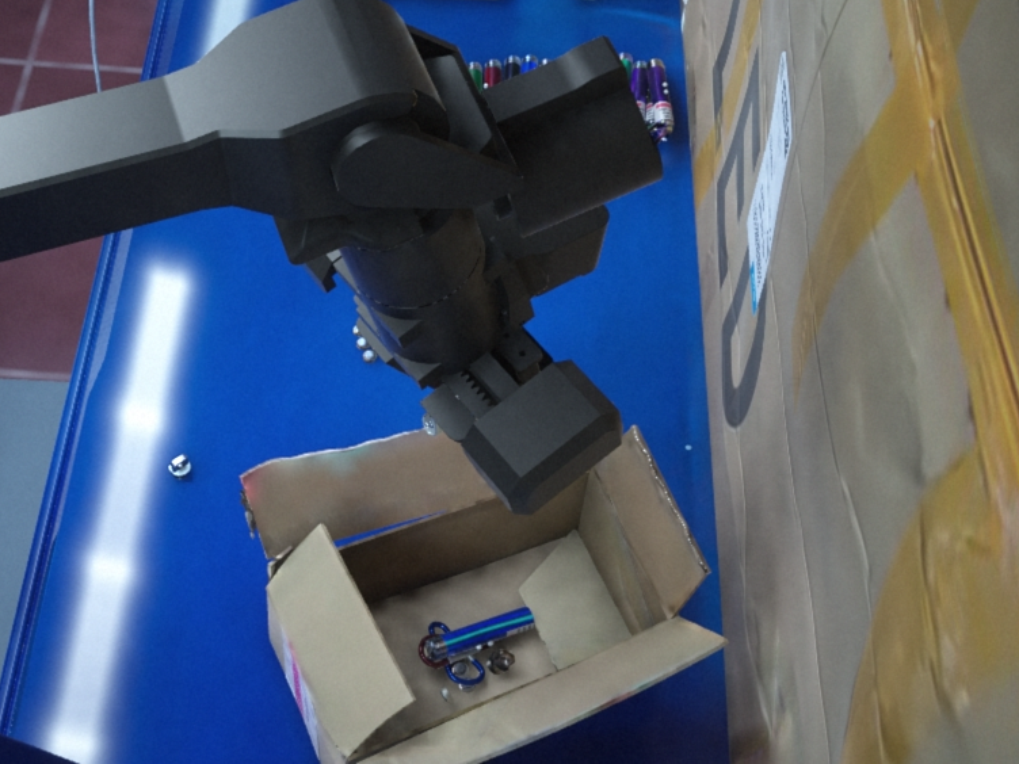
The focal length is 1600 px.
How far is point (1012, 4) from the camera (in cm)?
50.9
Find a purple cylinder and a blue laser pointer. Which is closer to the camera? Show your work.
Purple cylinder: pixel (657, 88), depth ~ 113.7 cm
Blue laser pointer: pixel (514, 621), depth ~ 88.2 cm
Compare the depths: 88.2 < 113.7
Closer to the camera: blue laser pointer
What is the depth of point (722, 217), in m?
1.015
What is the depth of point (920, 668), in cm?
53.9
